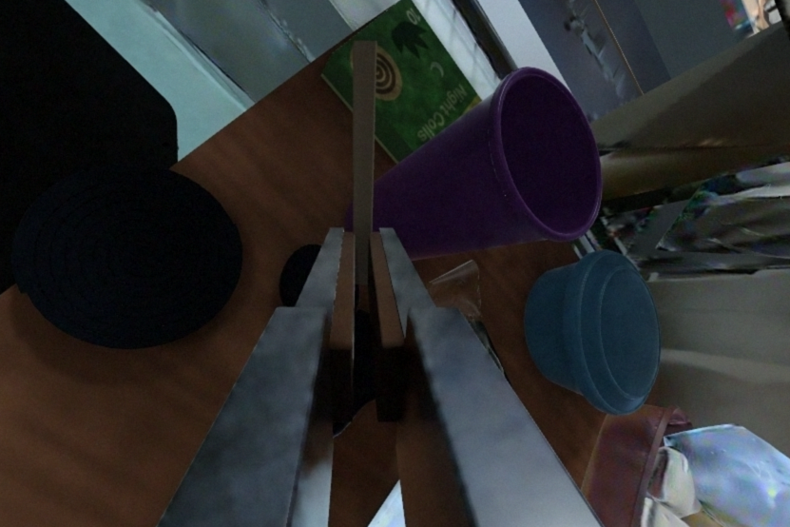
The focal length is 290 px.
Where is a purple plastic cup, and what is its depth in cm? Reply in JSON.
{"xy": [530, 153], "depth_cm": 19.5}
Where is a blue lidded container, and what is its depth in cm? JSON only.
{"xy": [606, 356], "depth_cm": 31.1}
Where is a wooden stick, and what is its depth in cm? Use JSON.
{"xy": [364, 73], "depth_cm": 6.3}
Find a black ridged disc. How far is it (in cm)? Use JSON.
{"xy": [140, 287], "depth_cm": 18.5}
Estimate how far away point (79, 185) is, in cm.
17.7
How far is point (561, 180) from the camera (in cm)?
18.3
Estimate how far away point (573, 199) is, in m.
0.174
